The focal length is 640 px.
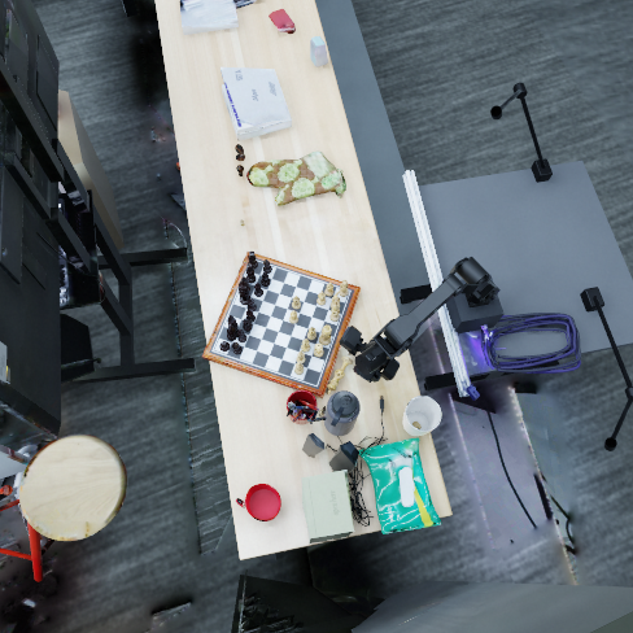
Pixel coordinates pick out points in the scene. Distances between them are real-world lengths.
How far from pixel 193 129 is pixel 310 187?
0.469m

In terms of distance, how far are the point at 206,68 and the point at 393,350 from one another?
1.335 meters

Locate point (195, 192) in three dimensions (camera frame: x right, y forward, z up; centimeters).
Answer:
(-40.0, 213.3, 40.7)

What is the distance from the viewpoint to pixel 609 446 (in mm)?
1604

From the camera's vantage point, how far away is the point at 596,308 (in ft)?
6.959

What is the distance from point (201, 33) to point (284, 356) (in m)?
1.301

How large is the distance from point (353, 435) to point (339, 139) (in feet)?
3.387

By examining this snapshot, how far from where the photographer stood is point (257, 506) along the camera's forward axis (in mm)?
1745

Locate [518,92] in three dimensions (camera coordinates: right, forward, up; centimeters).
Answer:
(60.7, 195.7, 67.4)

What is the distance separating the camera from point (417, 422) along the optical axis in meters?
1.845

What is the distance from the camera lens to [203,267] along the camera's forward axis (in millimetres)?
2027

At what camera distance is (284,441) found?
182.5 cm

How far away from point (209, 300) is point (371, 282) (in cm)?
50.9

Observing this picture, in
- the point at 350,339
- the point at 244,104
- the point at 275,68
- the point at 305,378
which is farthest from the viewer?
the point at 275,68

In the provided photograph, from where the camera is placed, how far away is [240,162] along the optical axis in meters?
2.185

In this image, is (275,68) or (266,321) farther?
(275,68)

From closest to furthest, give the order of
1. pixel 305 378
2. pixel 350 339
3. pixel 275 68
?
1. pixel 350 339
2. pixel 305 378
3. pixel 275 68

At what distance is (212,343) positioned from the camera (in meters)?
1.909

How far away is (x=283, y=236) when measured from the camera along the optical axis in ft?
6.831

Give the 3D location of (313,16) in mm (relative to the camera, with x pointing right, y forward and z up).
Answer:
(-13, 2452, 1127)

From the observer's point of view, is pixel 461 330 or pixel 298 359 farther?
pixel 461 330

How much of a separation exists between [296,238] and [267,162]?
0.282m

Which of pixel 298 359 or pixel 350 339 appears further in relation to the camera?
pixel 298 359
